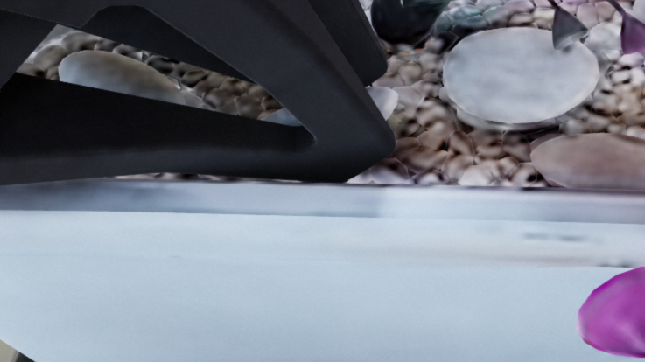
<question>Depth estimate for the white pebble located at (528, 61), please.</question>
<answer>14.0 cm</answer>
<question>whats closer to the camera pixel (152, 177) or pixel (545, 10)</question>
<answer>Pixel (152, 177)</answer>
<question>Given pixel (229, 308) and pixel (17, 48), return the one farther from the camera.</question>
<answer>Pixel (229, 308)</answer>
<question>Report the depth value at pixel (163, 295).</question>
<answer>15.4 cm</answer>
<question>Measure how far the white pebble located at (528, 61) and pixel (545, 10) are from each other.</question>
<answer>3.0 cm</answer>
